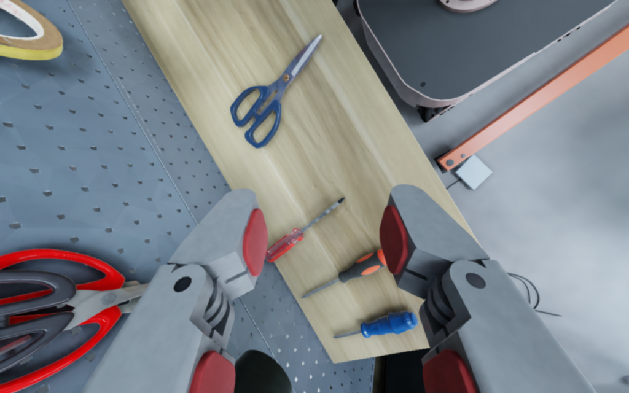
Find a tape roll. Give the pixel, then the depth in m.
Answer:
[46, 36], 0.219 m

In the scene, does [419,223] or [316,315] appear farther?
[316,315]

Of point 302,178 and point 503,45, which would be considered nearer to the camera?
point 302,178

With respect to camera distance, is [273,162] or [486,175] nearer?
[273,162]

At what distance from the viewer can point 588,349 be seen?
74.0 centimetres

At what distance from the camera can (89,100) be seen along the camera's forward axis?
0.25 meters

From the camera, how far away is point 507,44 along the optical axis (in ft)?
1.56

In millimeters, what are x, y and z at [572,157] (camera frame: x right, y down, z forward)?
(839, -127, 653)

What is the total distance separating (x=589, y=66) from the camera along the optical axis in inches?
20.04

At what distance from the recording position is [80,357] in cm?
15.5

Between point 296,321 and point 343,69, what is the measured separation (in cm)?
40.3

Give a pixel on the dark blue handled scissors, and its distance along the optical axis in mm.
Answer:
(292, 72), 282 mm

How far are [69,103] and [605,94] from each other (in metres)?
1.23

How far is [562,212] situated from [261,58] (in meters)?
1.04

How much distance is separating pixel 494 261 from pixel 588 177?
1.00 m

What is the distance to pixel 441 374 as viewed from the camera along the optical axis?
2.49 inches

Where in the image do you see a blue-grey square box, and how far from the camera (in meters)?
(474, 165), 0.728 meters

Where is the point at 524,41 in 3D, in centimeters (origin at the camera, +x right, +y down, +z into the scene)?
(48.6, -35.8, 46.4)

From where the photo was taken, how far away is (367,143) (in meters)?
0.27

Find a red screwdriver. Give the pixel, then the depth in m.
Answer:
[287, 244], 0.326 m

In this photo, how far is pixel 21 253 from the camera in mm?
153
